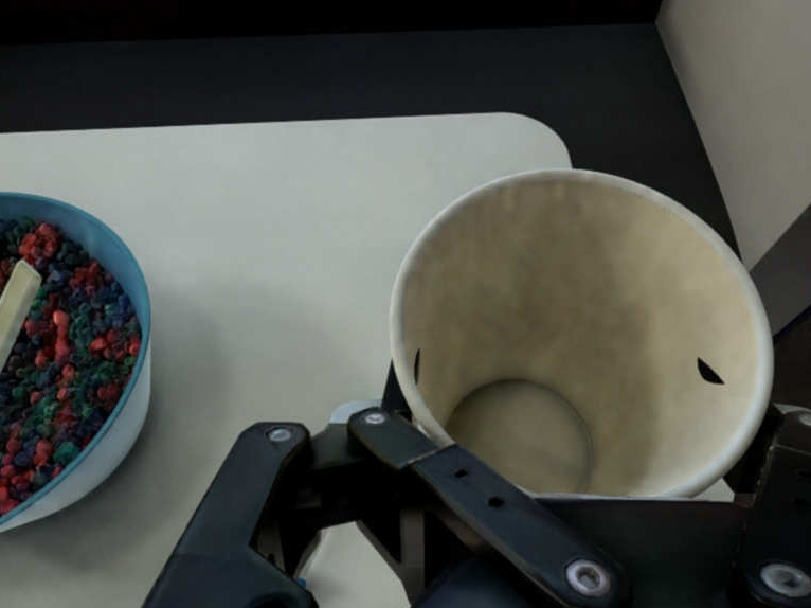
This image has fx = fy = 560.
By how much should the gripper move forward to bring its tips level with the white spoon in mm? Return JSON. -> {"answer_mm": 38}
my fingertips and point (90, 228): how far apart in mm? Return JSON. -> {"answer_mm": 237}
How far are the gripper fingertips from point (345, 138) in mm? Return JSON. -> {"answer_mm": 290}
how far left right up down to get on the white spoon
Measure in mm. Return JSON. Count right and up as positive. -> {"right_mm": -182, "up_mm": 11}
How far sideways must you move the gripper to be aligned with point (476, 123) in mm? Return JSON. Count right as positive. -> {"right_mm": -6}
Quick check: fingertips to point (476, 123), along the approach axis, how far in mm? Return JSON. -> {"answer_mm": 284}
